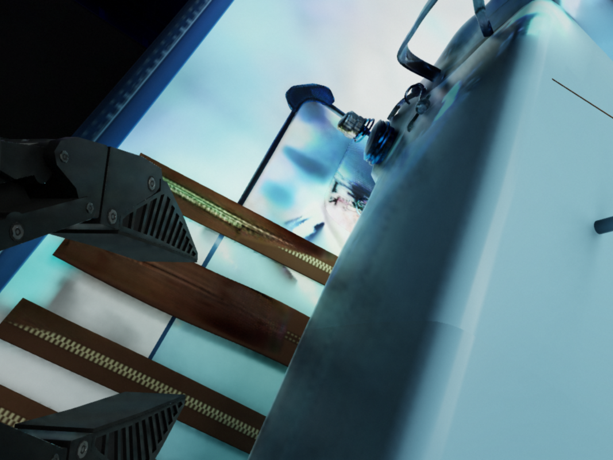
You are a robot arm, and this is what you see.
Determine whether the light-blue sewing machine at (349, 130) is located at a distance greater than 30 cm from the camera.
no
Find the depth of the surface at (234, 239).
31 cm
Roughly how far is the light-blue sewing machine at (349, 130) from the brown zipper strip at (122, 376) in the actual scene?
19 cm
